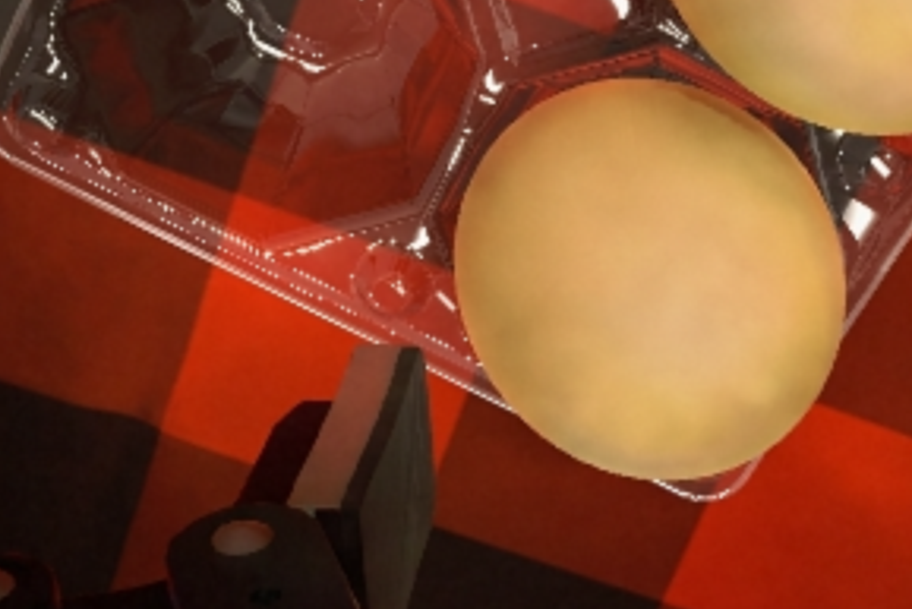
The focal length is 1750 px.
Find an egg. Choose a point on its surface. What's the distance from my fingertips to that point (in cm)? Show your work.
Where the fingertips would meet: pixel (696, 390), depth ≈ 18.7 cm
Egg: pixel (705, 332), depth ≈ 18.0 cm
Ahead = object depth - fingertip depth = 18.0 - 18.7 = -0.7 cm
Right of the fingertips ≈ 0.1 cm
Down from the fingertips ≈ -0.6 cm
Straight-line distance = √(ahead² + right² + down²) = √((-0.7)² + 0.1² + (-0.6)²) = 0.9 cm
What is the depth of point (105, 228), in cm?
24.6
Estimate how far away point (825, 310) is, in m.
0.192
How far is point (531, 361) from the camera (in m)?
0.187
